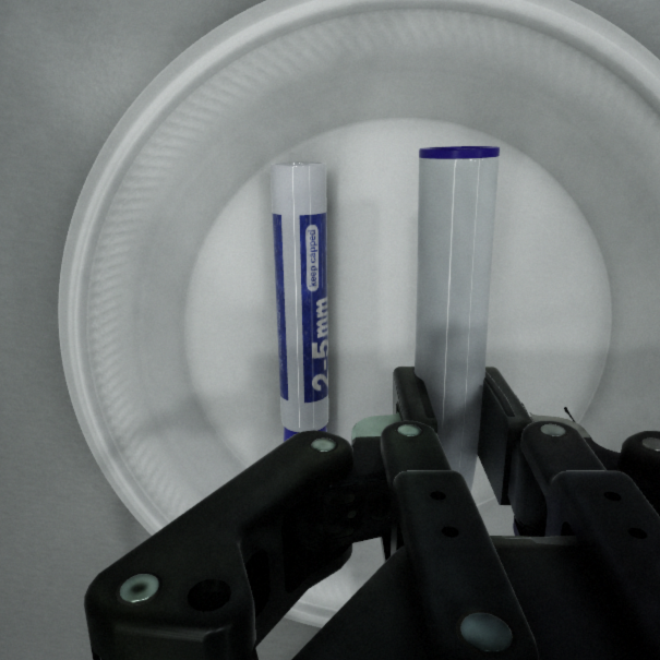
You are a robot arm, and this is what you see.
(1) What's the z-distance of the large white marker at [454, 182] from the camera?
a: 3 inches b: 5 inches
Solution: b: 5 inches
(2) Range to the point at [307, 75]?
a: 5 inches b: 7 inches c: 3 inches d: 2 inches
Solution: b: 7 inches
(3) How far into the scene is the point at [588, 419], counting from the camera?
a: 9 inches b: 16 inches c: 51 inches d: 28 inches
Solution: a: 9 inches
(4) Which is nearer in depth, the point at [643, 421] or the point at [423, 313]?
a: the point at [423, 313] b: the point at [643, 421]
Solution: a: the point at [423, 313]
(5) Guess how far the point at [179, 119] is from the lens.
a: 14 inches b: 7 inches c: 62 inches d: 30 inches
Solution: b: 7 inches
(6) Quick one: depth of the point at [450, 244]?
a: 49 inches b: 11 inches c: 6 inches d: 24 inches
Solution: c: 6 inches
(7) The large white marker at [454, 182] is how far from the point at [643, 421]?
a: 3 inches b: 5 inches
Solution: b: 5 inches
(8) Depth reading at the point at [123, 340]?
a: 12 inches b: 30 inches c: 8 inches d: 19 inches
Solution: c: 8 inches
